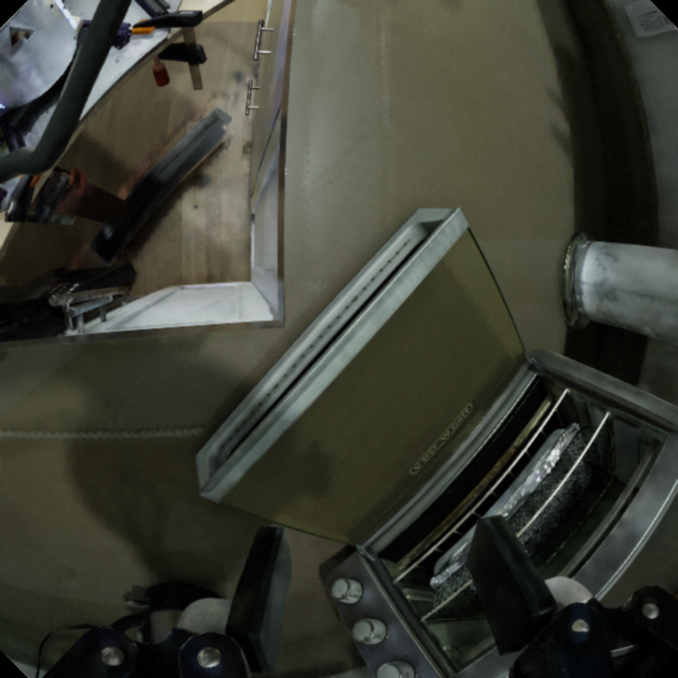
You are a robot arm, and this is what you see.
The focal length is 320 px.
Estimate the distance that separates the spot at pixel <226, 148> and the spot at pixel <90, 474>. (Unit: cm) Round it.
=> approx. 113 centimetres
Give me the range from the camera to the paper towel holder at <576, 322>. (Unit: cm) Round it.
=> approx. 42 centimetres
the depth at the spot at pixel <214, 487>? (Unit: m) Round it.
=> approx. 0.23 metres
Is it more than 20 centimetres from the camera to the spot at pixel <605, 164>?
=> yes
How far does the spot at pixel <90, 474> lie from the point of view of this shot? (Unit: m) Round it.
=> approx. 0.25 metres
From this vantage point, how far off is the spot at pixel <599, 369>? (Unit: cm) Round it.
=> approx. 50 centimetres
